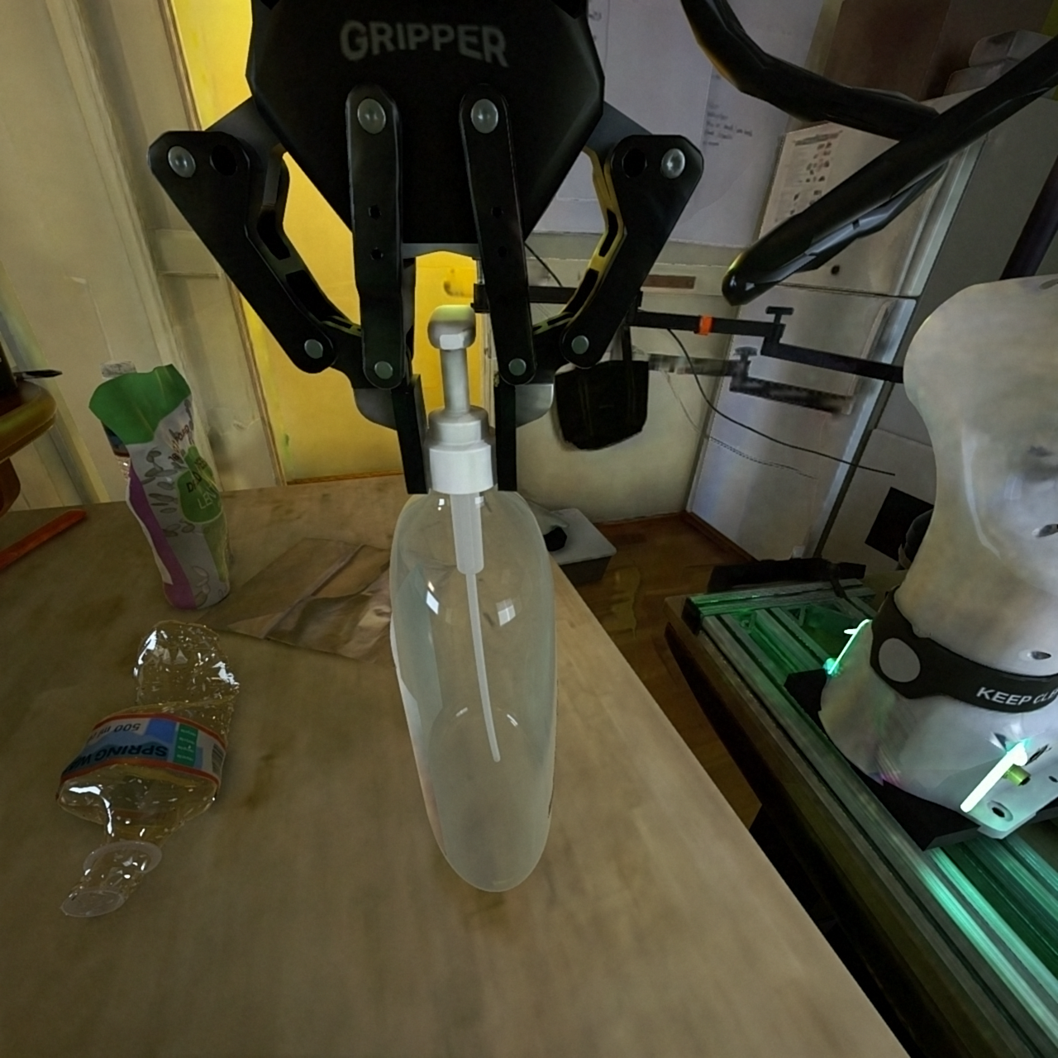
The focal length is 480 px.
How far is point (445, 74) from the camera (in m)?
0.109
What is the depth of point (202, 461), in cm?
46.4
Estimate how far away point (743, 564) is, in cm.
68.5
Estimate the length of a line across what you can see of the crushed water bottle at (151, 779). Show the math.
Actual span ≈ 8.0 cm
Endpoints: (86, 741), (204, 810)
Span in the image = √((204 − 86)² + (810 − 741)²) = 137 px
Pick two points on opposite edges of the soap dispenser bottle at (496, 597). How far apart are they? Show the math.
Actual span ≈ 6.0 cm
Endpoints: (391, 600), (554, 596)
Span in the image = √((554 − 391)² + (600 − 596)²) = 163 px
